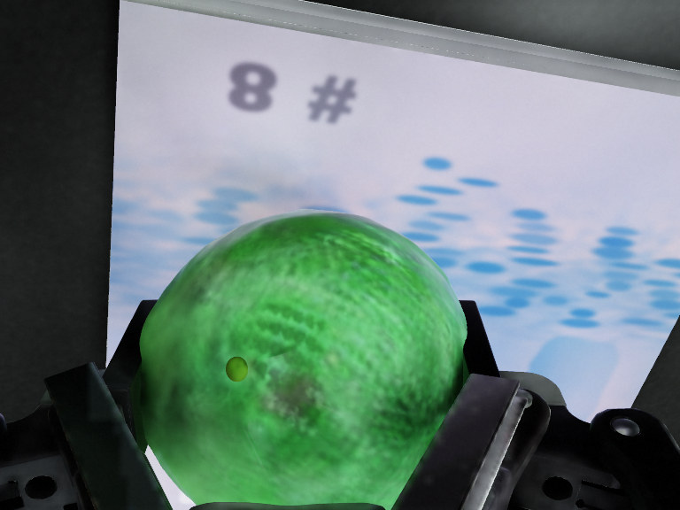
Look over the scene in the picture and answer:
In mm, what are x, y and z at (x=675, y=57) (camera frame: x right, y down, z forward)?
(108, -64, 225)

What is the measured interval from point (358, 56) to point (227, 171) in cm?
5.3

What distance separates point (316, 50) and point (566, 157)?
0.290 feet

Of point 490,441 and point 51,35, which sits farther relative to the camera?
point 51,35

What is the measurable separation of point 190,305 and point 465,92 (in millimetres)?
113

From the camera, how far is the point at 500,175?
0.742 ft

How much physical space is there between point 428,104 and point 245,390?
115mm

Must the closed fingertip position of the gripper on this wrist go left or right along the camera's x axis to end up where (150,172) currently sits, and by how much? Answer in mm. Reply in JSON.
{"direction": "left", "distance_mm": 50}

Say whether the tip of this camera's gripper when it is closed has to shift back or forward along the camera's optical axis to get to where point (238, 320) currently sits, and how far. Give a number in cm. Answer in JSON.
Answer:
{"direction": "back", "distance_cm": 5.0}

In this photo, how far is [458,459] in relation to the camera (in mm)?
109

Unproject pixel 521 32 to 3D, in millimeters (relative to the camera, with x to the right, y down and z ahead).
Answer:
(56, -69, 215)

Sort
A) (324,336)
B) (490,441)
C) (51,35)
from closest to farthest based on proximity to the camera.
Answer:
(490,441) → (324,336) → (51,35)

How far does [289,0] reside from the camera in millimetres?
201

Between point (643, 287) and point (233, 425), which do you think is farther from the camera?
point (643, 287)

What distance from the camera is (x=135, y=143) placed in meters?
0.207

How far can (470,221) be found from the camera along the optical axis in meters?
0.234

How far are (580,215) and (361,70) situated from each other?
93 mm

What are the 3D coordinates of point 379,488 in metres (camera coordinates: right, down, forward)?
(0.008, 0.047, 0.141)

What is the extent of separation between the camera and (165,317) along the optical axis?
146mm

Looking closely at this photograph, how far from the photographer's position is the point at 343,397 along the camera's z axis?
0.435 feet

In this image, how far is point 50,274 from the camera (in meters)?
0.242

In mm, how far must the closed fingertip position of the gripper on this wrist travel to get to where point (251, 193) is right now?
53

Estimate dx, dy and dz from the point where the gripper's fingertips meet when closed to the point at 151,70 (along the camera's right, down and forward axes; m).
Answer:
(-0.045, -0.069, 0.011)

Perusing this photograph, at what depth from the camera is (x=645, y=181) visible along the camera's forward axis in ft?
0.765

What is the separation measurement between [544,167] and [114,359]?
147 millimetres

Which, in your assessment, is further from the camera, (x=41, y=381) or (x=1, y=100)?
(x=41, y=381)

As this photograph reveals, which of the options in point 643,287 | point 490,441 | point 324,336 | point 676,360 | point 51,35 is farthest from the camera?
point 676,360
